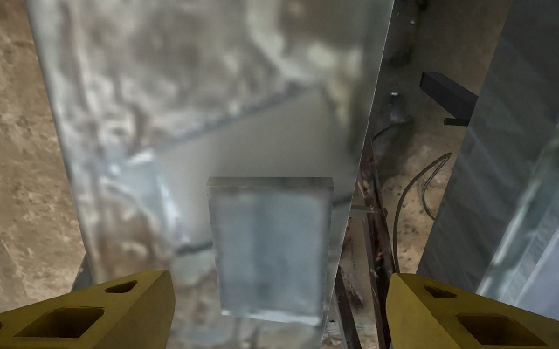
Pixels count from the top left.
TCP vertical move in camera frame for the point at (211, 188): up
claw tip to the small gray plate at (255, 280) distance: 1 cm
distance from fingertips to the point at (289, 283): 1 cm
